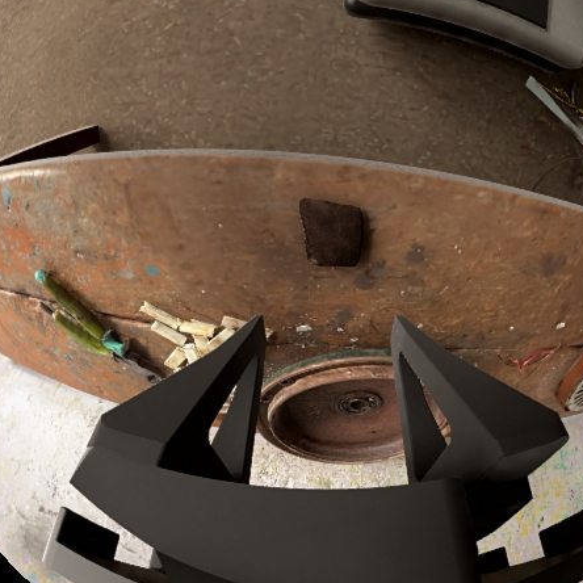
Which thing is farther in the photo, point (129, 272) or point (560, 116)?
point (560, 116)

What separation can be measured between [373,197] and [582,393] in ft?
1.24

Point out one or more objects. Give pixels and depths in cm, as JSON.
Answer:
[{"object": "green handled pliers", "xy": [82, 315], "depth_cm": 25.7}, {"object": "pale flat strip", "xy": [554, 107], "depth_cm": 42.2}]

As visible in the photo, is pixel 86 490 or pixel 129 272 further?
pixel 129 272

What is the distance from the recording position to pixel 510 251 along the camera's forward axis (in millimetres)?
178

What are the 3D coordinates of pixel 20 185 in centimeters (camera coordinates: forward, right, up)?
(19.1, -25.5, 8.5)

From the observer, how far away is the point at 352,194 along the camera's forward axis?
17.0 cm

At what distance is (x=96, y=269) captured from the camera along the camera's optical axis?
0.24 meters

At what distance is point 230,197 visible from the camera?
0.18m

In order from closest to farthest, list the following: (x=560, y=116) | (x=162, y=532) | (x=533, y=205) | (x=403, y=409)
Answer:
(x=162, y=532), (x=403, y=409), (x=533, y=205), (x=560, y=116)

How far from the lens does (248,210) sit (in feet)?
0.61

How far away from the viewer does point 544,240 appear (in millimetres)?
167

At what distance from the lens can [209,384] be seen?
6.8cm

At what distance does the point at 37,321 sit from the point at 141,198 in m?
0.29

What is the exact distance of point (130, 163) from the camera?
17.2 cm

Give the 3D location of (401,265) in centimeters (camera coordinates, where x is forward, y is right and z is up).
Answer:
(19.8, 7.5, 1.7)

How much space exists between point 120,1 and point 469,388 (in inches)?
36.10

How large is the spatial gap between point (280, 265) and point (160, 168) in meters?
0.10
